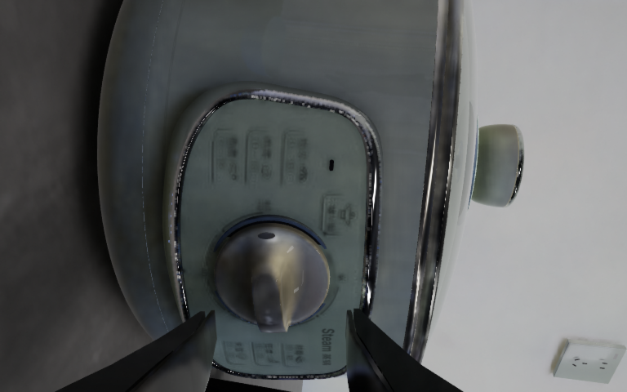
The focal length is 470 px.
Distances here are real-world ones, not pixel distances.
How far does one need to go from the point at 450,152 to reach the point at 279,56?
6.4cm

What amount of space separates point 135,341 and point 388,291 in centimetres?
14.8

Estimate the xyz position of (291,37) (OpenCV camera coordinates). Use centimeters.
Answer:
(-0.8, -5.3, 15.8)

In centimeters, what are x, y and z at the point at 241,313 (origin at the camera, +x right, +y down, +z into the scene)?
(-2.5, 4.0, 16.0)

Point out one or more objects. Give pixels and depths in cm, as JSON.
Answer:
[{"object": "clear steamer lid", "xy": [493, 149], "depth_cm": 24.2}]

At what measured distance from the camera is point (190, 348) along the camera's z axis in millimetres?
112

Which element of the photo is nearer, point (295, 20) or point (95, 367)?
point (295, 20)

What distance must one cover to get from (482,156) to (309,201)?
5.21 inches

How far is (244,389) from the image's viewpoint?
353 mm

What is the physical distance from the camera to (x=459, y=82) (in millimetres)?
152

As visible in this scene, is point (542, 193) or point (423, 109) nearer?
point (423, 109)

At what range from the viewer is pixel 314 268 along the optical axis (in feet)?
0.50

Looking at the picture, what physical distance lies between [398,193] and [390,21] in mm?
58

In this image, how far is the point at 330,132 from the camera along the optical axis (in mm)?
146

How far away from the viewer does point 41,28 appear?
159 mm

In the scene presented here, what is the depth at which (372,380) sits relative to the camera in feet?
0.32

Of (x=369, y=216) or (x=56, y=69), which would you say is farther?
(x=56, y=69)

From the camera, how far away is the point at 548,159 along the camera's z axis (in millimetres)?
604
